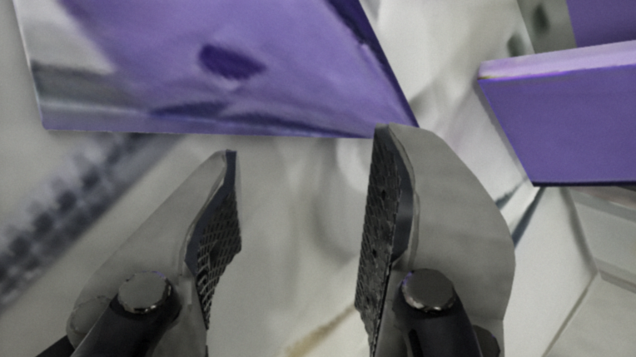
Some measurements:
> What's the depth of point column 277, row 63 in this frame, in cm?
Depth: 15.5 cm.
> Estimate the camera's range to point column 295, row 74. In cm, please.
The depth is 15.9 cm.
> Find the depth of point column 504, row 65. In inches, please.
The camera is 8.0 in from point column 504, row 65.
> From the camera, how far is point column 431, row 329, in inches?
Somewhere near 2.8 in.
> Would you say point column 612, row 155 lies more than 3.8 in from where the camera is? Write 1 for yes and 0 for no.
1
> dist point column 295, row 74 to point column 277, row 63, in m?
Around 0.007 m.
